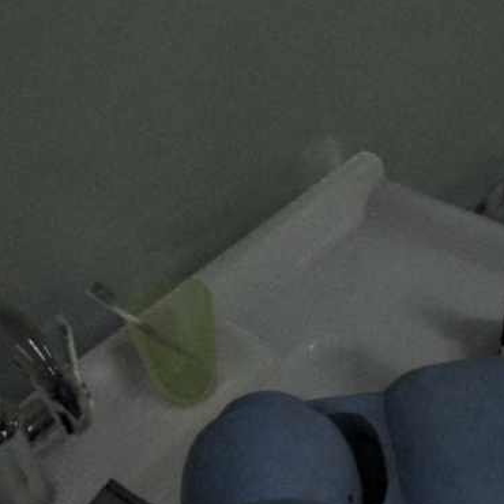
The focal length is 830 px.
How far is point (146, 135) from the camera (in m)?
0.893
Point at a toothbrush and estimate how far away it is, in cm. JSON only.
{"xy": [98, 294], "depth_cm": 62.6}
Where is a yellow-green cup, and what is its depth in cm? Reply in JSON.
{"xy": [183, 301], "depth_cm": 74.3}
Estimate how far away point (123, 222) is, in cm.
91.5
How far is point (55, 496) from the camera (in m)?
0.678
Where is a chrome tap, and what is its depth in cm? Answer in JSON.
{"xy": [21, 497], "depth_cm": 64.3}
